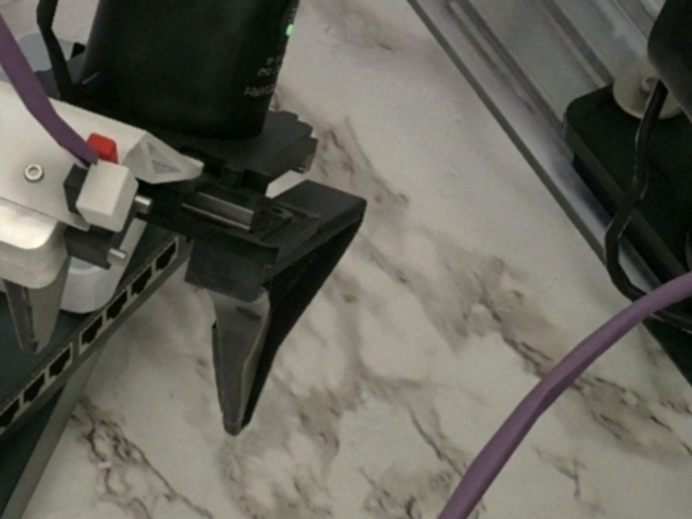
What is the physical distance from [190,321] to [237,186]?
0.322m

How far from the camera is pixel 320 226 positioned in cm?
118.6

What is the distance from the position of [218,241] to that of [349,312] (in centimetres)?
33.4

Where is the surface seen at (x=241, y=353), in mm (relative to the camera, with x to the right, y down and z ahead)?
(-31, 28, 1201)

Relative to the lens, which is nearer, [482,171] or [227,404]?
[227,404]

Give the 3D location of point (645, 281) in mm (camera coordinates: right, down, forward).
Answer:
(111, 8, 1483)

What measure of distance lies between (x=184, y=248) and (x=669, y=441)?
0.612ft

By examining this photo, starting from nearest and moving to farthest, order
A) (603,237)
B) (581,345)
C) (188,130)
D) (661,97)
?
(581,345) < (188,130) < (661,97) < (603,237)

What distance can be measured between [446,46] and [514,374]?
6.50 inches

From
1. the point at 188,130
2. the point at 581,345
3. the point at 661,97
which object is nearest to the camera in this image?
the point at 581,345

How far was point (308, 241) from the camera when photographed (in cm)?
117.5

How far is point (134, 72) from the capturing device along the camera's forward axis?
3.786 ft

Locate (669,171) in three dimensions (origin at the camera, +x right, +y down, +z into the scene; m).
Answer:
(0.120, -0.033, 1.485)

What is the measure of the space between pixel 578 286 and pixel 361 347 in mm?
87

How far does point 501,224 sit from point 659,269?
6.2 centimetres

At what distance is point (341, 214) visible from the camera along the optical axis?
3.949 feet

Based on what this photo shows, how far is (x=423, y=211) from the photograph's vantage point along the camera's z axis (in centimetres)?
149.7

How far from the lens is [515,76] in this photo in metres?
1.557

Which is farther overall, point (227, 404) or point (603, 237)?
point (603, 237)

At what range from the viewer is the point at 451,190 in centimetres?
150.4

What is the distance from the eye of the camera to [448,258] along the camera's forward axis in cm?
148.3

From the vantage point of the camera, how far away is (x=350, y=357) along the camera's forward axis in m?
1.451
